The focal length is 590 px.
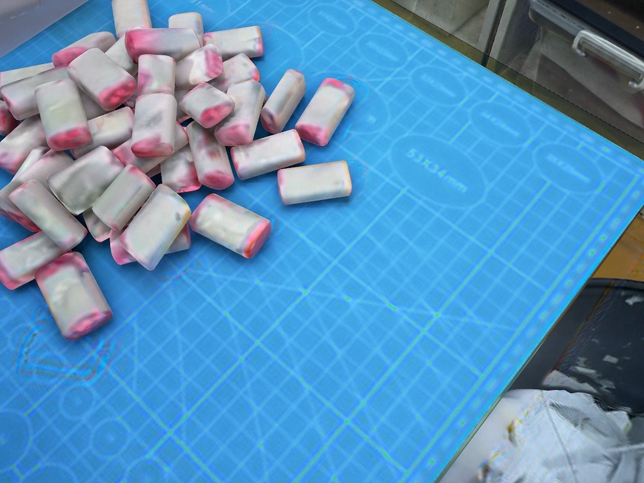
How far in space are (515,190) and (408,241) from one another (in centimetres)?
5.9

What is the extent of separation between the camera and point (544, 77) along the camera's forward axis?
111.1cm

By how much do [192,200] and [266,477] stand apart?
0.131 m

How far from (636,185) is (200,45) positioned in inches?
8.89

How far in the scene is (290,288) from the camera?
0.858 ft

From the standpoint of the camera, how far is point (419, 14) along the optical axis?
1.277 meters

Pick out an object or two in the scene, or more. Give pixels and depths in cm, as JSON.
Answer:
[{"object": "unwrapped sweet", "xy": [215, 105], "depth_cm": 27.1}, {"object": "candy", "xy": [70, 231], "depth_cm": 25.4}]

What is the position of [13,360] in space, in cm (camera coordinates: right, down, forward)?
(-13.1, 5.1, 25.1)

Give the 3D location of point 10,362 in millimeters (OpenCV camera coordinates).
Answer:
(-132, 51, 250)

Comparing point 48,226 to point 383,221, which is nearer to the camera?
point 48,226

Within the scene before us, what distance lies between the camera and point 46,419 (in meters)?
0.239

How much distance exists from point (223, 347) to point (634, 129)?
40.32 inches

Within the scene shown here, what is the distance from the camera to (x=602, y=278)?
0.527m

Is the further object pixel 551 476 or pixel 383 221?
pixel 551 476

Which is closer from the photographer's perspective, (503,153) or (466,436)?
(466,436)

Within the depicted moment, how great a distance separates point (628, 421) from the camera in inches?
26.43

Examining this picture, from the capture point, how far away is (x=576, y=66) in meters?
1.032

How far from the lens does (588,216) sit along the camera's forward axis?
0.274 metres
